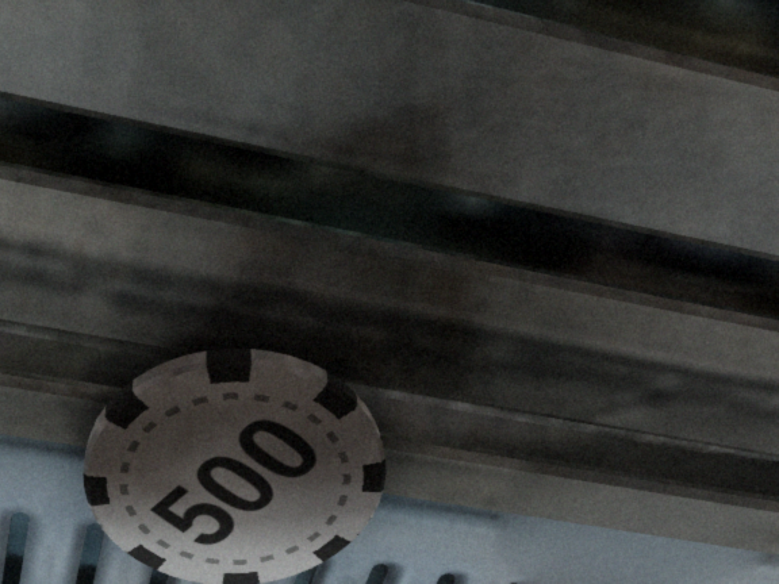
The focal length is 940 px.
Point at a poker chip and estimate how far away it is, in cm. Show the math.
Position in the image: (192, 492)
Endpoints: (83, 466), (385, 466)
Span in the image = 385 - 83 = 302 px
Real span ≈ 3.9 cm
Depth = focal length × real span / span in the image = 940 × 3.9 / 302 = 12.1 cm
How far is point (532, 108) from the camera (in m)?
0.107
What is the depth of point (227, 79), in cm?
10.4
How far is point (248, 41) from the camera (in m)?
0.102
